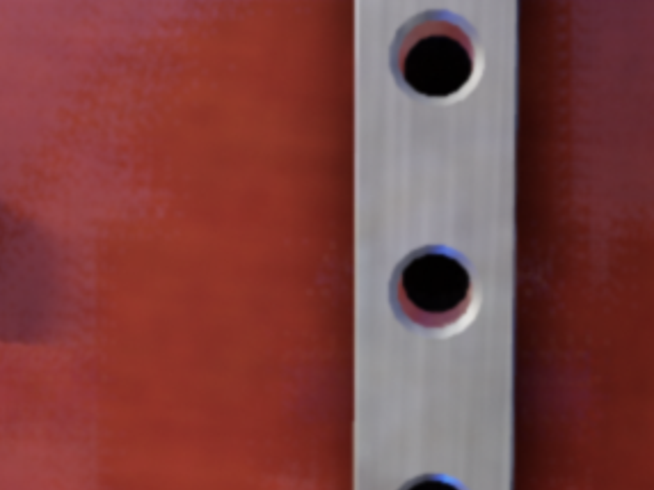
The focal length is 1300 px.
The metal bar at (417,161) is at a depth of 111 millimetres.
Going straight from the metal bar at (417,161) to point (499,218) covers 9 millimetres.
The estimated depth of point (385,470) from the camera is 113 millimetres.
The distance from the camera to point (499,218) is 111 millimetres.
